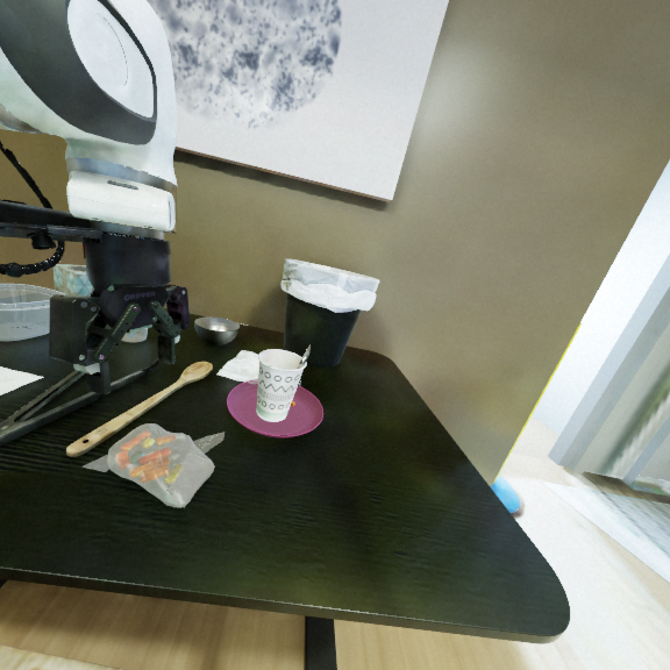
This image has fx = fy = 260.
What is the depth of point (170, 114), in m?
0.243
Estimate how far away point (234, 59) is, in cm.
72.7
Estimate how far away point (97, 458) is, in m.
0.339
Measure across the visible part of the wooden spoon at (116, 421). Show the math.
True size ~ 29.6 cm
Endpoints: (66, 454), (210, 363)
Size in the image = sqrt((210 - 66)**2 + (454 - 363)**2) = 170 px
